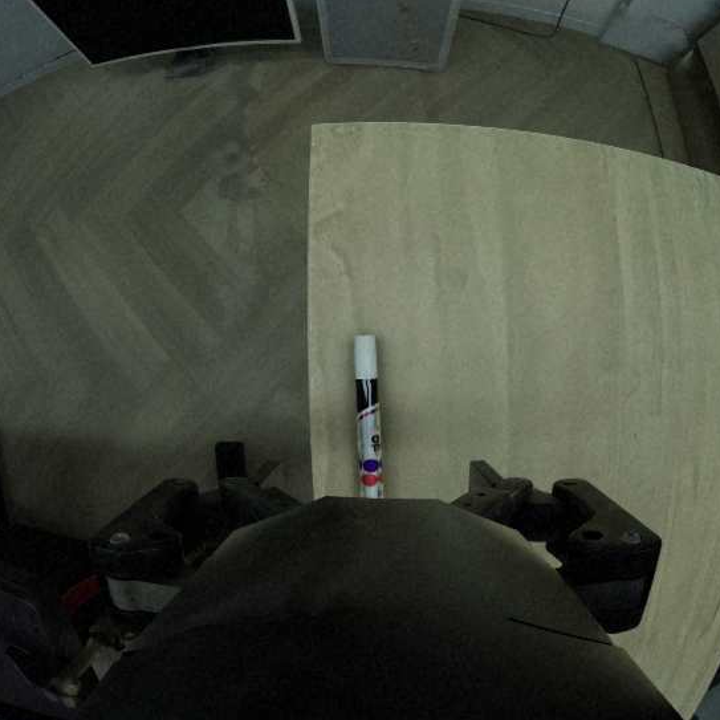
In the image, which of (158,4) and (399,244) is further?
(158,4)

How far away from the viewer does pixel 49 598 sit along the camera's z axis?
228 mm

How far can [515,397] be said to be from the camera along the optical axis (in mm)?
264

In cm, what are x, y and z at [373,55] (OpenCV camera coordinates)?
(2.9, -84.8, 88.0)

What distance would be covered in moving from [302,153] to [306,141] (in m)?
0.039

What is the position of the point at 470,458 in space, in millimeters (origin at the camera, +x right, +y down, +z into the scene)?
(77, 69, 265)

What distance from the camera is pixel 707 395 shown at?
0.847 ft

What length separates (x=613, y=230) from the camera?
0.258 metres

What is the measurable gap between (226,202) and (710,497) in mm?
1131

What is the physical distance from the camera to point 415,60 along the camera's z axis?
885 millimetres

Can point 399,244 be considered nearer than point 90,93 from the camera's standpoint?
Yes

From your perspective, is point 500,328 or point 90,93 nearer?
point 500,328

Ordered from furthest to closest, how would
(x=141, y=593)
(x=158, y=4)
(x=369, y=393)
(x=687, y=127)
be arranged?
(x=687, y=127) > (x=158, y=4) > (x=369, y=393) > (x=141, y=593)

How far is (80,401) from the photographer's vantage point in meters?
0.989

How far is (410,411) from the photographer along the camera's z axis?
0.266 m

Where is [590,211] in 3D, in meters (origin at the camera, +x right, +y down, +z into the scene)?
(0.179, -0.115, 0.258)

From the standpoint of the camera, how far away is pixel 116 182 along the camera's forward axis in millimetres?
971

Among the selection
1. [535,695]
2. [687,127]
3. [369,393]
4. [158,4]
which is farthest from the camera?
[687,127]

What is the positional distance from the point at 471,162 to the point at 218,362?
33.52 inches

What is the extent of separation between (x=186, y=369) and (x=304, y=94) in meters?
0.829

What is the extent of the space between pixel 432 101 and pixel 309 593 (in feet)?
3.906

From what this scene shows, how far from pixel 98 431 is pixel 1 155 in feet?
4.032

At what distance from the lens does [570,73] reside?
0.918 metres
